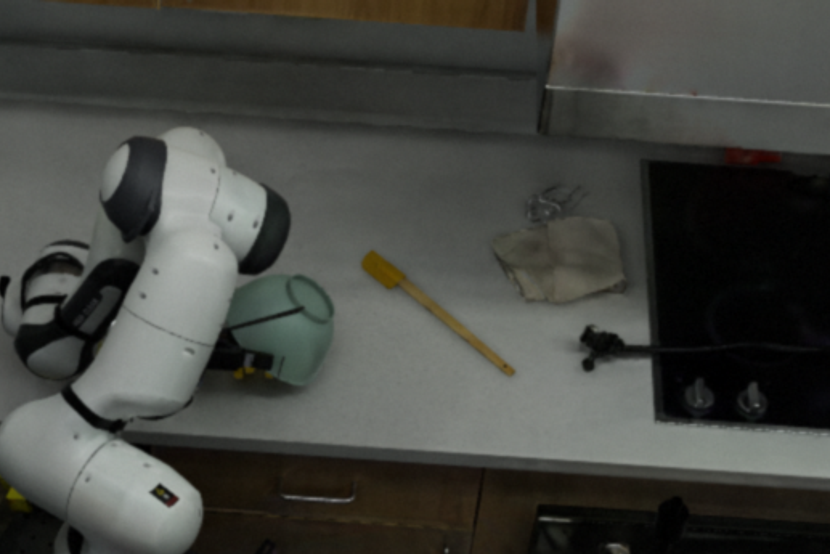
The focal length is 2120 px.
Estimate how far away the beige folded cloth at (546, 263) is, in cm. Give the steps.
True span ≈ 17.2 cm
Endpoints: (502, 271), (621, 250)
Span in pixels = √((621 − 502)² + (271 − 250)²) = 121 px
Distance from the camera = focal length × true span ÷ span in pixels = 2120 × 17.2 ÷ 121 = 301.4 cm
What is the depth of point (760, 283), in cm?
303.0
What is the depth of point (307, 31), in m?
3.106
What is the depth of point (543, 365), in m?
2.929
